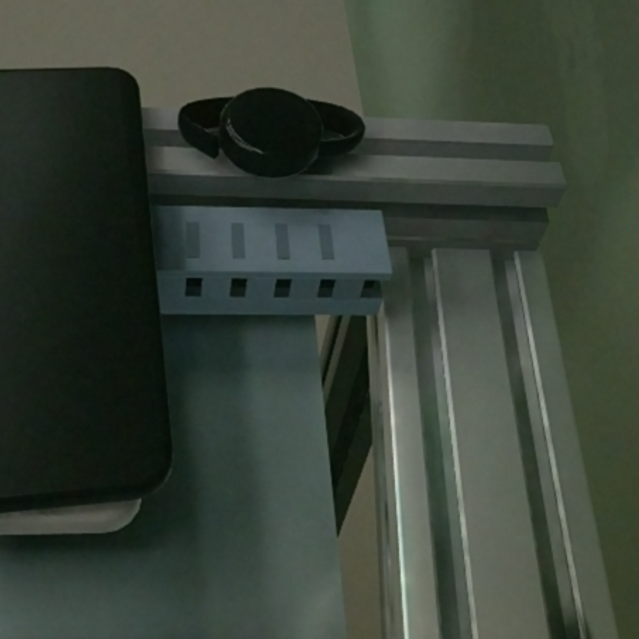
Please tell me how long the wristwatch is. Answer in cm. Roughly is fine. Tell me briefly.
6 cm.

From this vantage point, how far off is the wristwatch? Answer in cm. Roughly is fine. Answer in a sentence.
It's roughly 32 cm from the lens.

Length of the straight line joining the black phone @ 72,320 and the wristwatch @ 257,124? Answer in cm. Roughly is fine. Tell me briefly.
roughly 9 cm

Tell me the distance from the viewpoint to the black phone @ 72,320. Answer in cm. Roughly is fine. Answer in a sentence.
I'd say 27 cm.

